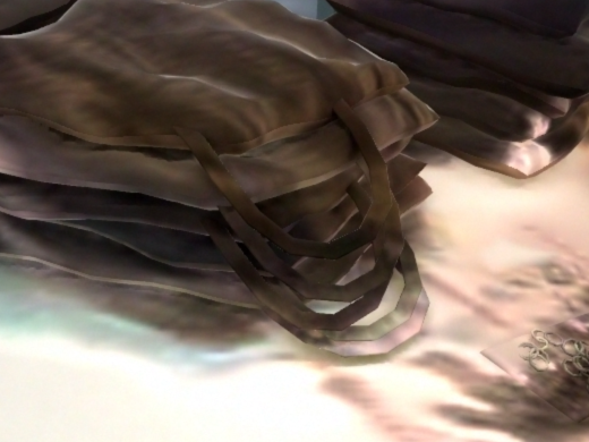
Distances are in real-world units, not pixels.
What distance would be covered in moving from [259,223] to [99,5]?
346mm

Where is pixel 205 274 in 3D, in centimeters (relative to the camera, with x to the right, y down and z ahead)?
(-7.9, 4.8, 52.8)

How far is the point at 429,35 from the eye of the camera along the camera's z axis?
2.245 ft

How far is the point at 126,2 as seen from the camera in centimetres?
64.1

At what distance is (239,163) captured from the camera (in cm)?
45.3

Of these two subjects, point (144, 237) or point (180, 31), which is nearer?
point (144, 237)

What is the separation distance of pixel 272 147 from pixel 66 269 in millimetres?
223

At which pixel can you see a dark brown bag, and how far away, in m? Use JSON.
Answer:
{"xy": [202, 87], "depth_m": 0.478}

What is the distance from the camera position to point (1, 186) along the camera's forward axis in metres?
0.53

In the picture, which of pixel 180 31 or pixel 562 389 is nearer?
pixel 562 389

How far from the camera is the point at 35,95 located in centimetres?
49.7

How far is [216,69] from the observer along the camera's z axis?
0.54 metres

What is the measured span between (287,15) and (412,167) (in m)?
0.22

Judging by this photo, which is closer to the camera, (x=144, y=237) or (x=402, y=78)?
(x=144, y=237)

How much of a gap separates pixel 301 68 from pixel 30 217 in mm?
268

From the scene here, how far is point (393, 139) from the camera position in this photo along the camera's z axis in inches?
21.96

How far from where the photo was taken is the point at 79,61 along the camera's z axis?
1.721 feet

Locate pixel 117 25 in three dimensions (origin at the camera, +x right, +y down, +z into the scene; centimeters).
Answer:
(-17.7, -19.6, 59.9)
